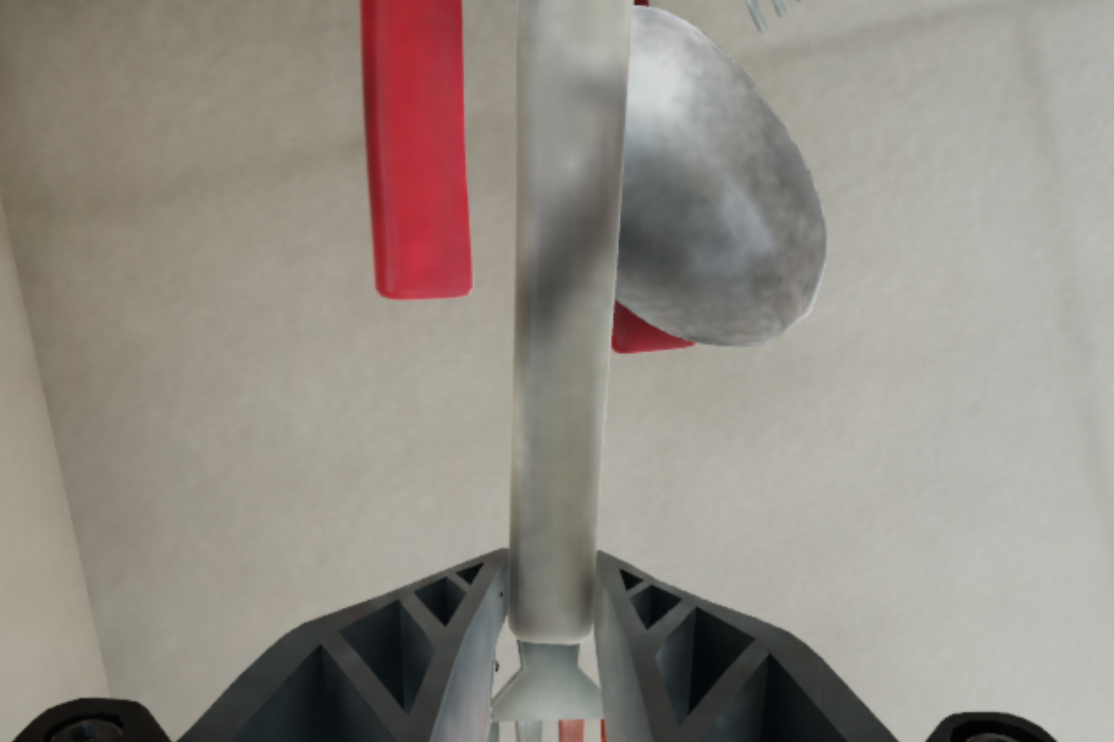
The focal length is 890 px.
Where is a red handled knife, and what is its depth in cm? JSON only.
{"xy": [392, 25], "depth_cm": 13.5}
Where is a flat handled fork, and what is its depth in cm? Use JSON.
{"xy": [559, 370], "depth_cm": 10.1}
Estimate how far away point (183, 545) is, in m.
0.277
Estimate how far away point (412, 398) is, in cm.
27.1
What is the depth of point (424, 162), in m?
0.141
